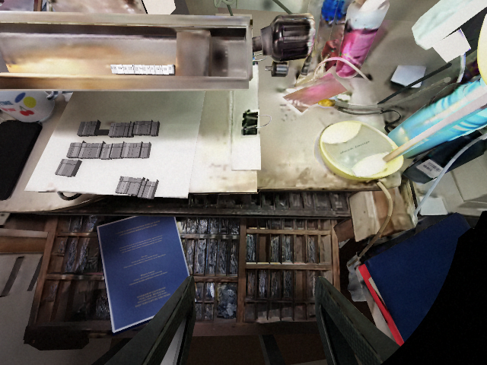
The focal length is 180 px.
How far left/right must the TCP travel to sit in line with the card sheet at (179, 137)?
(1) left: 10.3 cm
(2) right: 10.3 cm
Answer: (1) left: 10.3 cm
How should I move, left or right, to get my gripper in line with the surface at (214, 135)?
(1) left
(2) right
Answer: (1) left
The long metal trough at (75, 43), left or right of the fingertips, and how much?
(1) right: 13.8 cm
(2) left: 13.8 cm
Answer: (2) left: 13.8 cm
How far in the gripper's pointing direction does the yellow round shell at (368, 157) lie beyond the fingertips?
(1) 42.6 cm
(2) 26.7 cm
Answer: (2) 26.7 cm
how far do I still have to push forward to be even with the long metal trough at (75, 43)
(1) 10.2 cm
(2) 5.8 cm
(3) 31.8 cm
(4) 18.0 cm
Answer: (1) 10.2 cm
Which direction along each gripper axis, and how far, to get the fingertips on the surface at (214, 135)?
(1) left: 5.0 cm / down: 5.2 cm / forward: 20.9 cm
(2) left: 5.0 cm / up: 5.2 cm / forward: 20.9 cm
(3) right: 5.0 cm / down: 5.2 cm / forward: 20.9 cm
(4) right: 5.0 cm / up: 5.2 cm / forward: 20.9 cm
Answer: (2) left: 5.0 cm / up: 5.2 cm / forward: 20.9 cm
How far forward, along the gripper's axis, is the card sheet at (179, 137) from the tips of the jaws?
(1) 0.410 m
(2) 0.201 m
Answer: (2) 0.201 m
